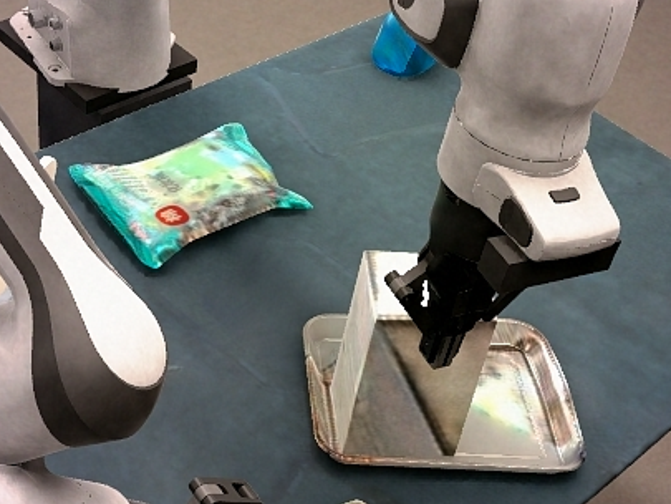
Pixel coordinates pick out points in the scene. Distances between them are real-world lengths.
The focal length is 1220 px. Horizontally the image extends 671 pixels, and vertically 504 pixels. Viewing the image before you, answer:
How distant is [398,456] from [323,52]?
2.249ft

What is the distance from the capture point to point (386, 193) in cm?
143.2

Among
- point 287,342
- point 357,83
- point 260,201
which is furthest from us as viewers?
point 357,83

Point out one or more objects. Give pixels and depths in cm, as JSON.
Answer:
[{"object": "silver metal tray", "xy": [531, 390], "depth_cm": 122.4}]

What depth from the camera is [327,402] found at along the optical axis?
1.175 meters

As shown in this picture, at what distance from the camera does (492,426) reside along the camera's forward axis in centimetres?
117.9

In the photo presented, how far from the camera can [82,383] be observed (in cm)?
67.1

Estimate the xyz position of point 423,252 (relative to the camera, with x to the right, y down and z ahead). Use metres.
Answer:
(0.060, 0.001, 0.838)

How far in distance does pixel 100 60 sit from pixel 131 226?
0.914 feet

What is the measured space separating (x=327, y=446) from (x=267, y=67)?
0.649 m

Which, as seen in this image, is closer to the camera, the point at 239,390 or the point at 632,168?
the point at 239,390

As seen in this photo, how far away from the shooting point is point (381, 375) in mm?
1052

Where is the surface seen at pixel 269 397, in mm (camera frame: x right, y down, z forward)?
(-64, 139, 1172)

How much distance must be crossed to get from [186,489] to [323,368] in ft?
0.657

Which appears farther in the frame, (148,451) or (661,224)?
(661,224)

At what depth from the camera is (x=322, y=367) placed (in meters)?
1.208

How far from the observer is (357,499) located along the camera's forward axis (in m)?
1.078

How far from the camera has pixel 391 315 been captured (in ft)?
3.296
